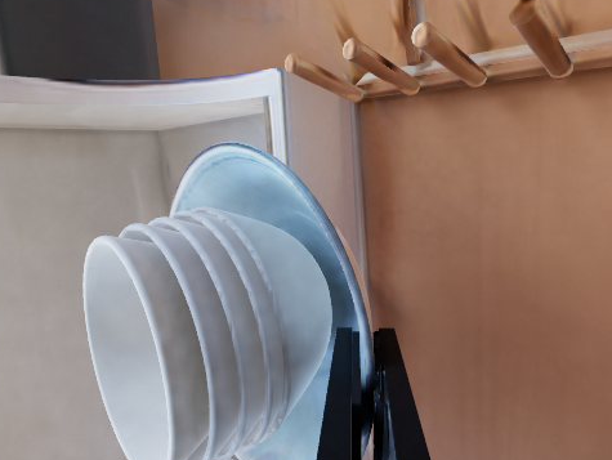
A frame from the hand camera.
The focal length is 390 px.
Of the pair the wooden plate rack at pixel (583, 52) and the point at (142, 175), the one farther out is the point at (142, 175).
Of the point at (18, 365) and the small white bowl at pixel (312, 315), the one nearer the lens is the small white bowl at pixel (312, 315).
The point at (367, 325) has a depth from the camera of 0.133 m.
Of the point at (119, 418) and the point at (27, 357), the lower depth value goes to the point at (119, 418).
